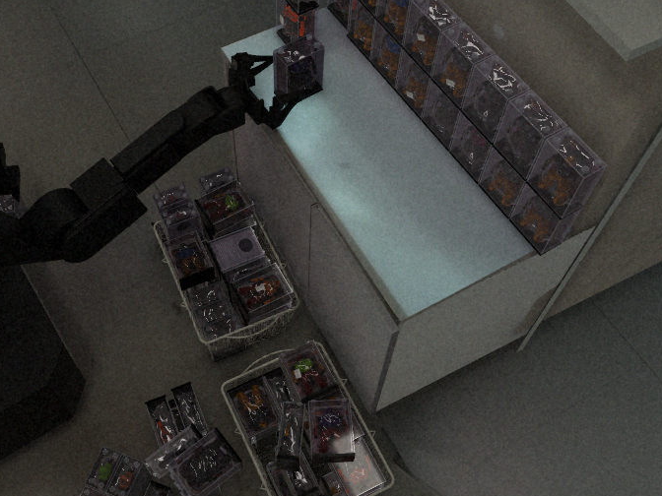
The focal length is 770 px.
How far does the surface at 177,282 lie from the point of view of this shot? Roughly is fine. About 177 centimetres
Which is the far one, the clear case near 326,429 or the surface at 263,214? The surface at 263,214
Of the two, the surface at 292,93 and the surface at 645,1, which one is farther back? The surface at 292,93
